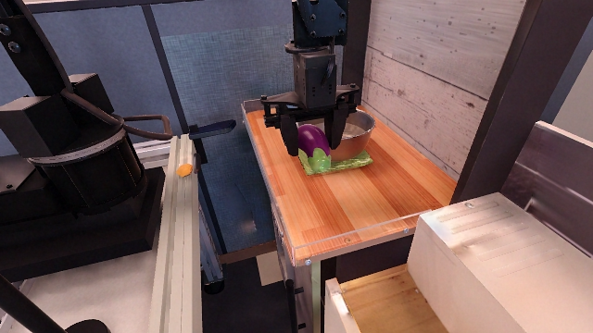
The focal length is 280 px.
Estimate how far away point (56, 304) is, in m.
0.315
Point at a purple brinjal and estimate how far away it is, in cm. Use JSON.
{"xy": [321, 155], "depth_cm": 28.0}
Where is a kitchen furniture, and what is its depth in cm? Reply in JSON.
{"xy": [334, 302], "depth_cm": 33.3}
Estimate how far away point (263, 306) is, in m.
0.781
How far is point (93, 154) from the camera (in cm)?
28.0
